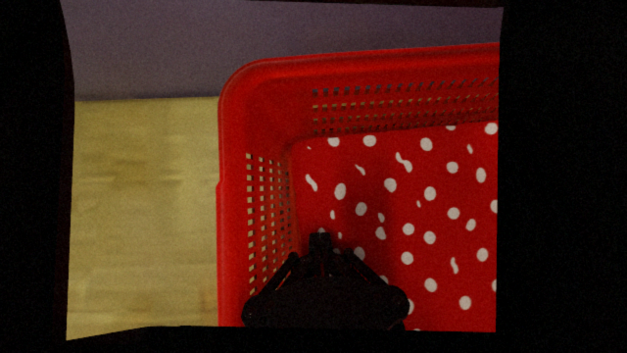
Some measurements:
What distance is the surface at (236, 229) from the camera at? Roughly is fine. 4 in.
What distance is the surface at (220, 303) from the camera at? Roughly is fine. 4 in.
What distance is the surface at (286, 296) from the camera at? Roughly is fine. 4 in.
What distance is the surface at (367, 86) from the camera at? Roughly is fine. 9 in.
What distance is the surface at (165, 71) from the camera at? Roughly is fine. 7 in.
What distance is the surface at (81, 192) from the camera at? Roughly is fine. 9 in.
